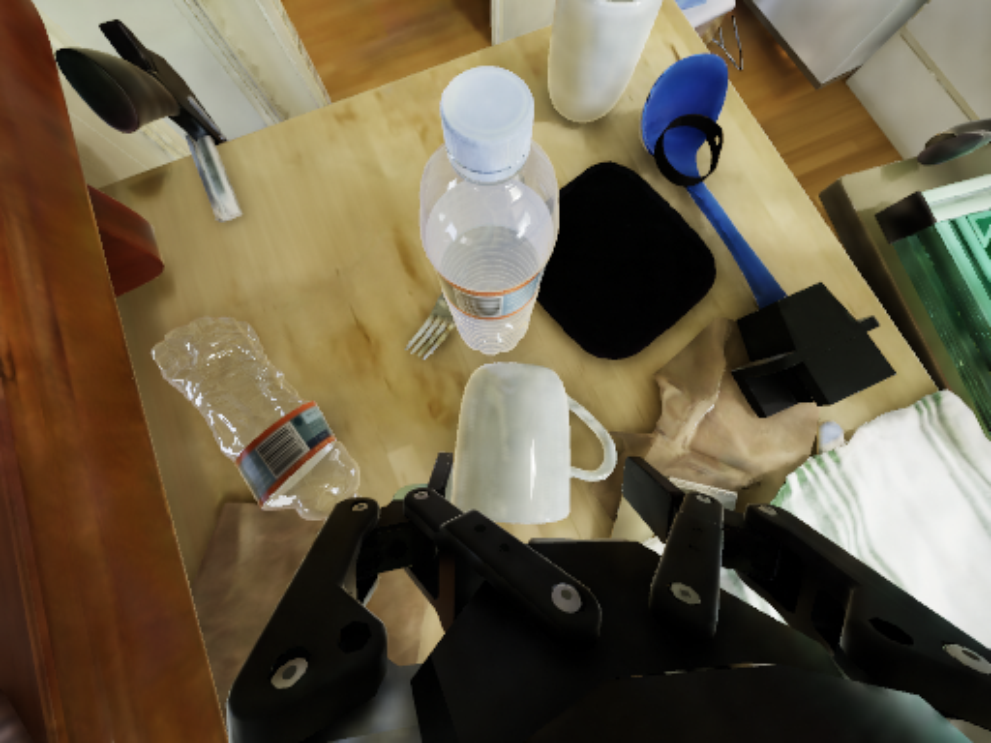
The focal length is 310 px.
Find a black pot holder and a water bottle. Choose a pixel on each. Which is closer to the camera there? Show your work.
Black pot holder: pixel (602, 260), depth: about 28.7 cm
Water bottle: pixel (473, 229), depth: about 11.4 cm
Depths: 11.4 < 28.7
Answer: water bottle
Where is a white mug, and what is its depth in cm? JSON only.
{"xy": [492, 436], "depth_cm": 19.3}
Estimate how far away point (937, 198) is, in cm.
34.1
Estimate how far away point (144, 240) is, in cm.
21.5
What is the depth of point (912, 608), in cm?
7.0
